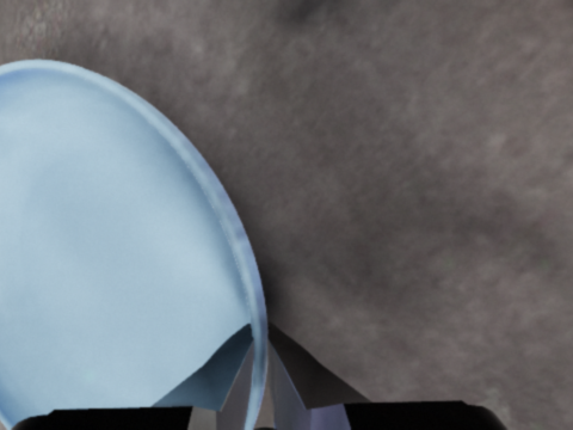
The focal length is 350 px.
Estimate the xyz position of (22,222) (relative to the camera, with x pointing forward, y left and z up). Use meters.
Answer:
(0.190, 0.145, -0.004)

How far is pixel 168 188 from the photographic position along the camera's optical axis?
147 millimetres

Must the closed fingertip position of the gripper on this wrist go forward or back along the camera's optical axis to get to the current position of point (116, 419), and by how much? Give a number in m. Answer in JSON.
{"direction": "back", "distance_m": 0.079}

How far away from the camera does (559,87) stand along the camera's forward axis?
0.345 feet

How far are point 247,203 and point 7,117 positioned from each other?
120 mm

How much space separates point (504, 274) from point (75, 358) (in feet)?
0.708

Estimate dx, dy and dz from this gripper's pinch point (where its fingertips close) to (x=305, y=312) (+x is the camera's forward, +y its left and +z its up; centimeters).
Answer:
(2.3, -1.8, 0.2)

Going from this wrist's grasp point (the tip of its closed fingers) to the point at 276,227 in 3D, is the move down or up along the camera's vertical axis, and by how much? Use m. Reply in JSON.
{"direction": "up", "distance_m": 0.040}

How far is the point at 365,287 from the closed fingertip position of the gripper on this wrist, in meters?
0.046

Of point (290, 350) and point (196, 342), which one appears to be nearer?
point (290, 350)

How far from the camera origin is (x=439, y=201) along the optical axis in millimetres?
124

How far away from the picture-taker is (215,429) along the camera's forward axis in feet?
0.231

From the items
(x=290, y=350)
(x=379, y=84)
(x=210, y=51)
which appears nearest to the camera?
(x=290, y=350)

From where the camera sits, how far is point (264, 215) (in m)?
0.152

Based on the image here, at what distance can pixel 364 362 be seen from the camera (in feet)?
0.485

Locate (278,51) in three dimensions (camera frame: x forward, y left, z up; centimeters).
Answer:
(13.5, 0.3, 6.3)

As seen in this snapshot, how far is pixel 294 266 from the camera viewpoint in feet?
0.497

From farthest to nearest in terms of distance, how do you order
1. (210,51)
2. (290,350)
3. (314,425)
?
1. (210,51)
2. (290,350)
3. (314,425)

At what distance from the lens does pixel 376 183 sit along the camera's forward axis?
131mm

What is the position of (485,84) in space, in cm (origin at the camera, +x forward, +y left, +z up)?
(11.2, -6.4, 4.2)

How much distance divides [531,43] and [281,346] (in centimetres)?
11.9

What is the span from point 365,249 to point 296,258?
3.0 centimetres

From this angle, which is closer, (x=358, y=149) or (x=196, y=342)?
(x=358, y=149)

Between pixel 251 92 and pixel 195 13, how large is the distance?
0.042 metres

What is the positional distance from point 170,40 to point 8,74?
2.54 inches

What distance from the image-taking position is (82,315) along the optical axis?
185mm

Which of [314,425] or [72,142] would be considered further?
[72,142]
